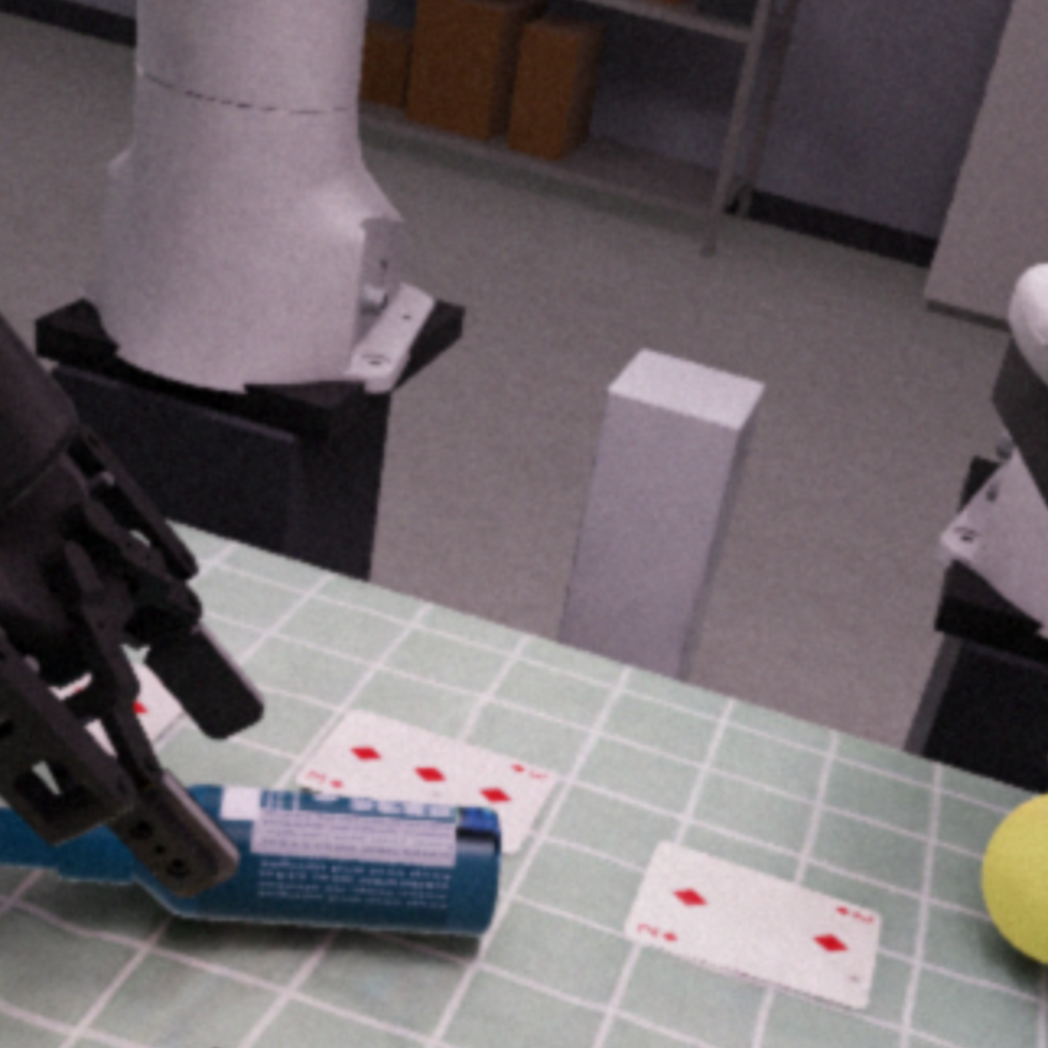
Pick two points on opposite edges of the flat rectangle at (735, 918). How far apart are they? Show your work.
True size ≈ 8.6 cm
Edge pixels: (641, 887), (874, 965)
Apparent size = √((874 − 641)² + (965 − 887)²) = 246 px
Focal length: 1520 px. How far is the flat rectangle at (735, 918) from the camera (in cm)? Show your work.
Distance from the camera = focal length × true size / apparent size = 1520 × 8.6 / 246 = 53.1 cm
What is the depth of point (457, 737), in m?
0.60
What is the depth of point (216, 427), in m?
0.80
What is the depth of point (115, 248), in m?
0.81
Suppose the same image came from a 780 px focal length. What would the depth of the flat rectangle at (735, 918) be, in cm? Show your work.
Distance from the camera = focal length × true size / apparent size = 780 × 8.6 / 246 = 27.3 cm
